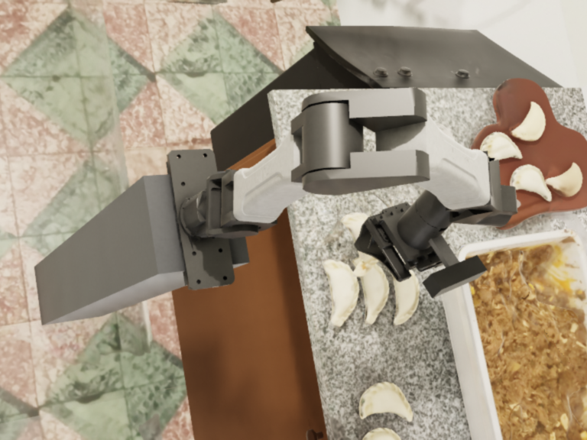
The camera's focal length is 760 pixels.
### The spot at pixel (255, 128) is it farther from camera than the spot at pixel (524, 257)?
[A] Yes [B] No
A

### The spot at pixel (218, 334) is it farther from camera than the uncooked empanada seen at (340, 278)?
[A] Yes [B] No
A

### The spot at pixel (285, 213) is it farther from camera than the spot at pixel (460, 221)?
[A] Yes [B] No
A

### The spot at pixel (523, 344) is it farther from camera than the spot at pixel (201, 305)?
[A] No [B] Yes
A

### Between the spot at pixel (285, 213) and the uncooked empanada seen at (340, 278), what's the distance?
0.2 m

